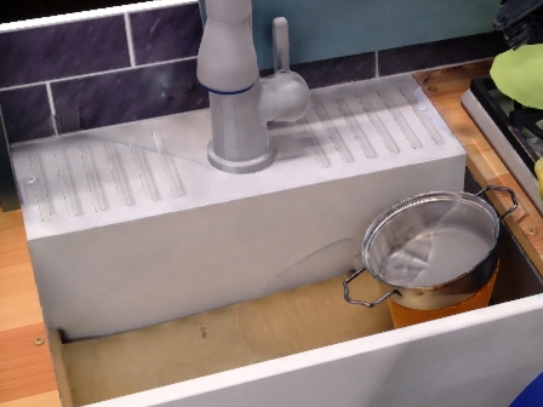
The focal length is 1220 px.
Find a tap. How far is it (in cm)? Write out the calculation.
Position in the image: (290, 87)
Edge pixels: (276, 18), (293, 121)
Size in the image = √((293 - 276)² + (121 - 18)²) = 104 px
Physical size ≈ 7.5 cm
Distance = focal length × physical size / size in the image = 1220 × 7.5 / 104 = 88.0 cm
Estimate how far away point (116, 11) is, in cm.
87.4
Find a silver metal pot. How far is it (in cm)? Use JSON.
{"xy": [403, 246], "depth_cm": 89.0}
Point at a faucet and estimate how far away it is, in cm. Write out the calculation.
Position in the image: (219, 70)
Edge pixels: (201, 43), (253, 43)
Size in the image = 253 - 201 = 52 px
Physical size ≈ 3.0 cm
Distance = focal length × physical size / size in the image = 1220 × 3.0 / 52 = 70.4 cm
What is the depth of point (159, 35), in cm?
89.5
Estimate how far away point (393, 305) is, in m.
0.85
